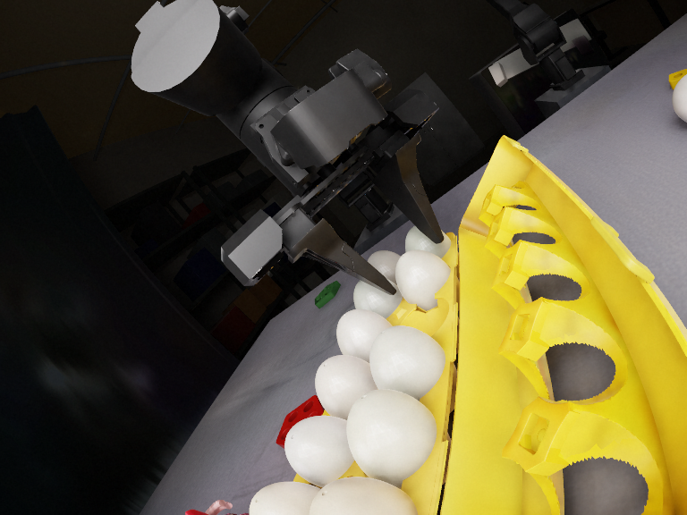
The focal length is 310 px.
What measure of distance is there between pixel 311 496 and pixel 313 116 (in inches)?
6.71

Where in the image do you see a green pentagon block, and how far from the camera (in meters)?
[324, 298], 0.480 meters

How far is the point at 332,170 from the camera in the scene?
21.0cm

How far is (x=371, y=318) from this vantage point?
0.206m

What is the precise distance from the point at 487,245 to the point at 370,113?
101 millimetres

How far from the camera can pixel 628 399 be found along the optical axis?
0.175 ft

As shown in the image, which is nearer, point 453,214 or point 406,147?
point 406,147

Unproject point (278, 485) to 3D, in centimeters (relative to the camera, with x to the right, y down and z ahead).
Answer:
(-2.9, 10.2, 11.3)

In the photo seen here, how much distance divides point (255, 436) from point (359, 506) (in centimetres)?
24.7

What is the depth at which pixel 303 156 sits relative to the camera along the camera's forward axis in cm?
15.4

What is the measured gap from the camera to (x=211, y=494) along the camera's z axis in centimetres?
23.0

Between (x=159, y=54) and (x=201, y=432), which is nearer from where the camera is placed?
(x=159, y=54)

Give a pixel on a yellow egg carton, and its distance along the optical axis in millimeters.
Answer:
(630,325), 72 millimeters

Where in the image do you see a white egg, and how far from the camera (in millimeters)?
(412,279), 210 millimeters

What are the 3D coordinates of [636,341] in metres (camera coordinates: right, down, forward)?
(0.093, 0.027, 0.066)

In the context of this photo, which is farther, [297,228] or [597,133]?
[597,133]

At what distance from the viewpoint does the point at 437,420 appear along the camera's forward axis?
11.7 cm

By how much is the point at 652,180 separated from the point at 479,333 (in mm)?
168

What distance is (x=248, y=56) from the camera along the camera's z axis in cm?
14.4

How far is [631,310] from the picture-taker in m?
0.073
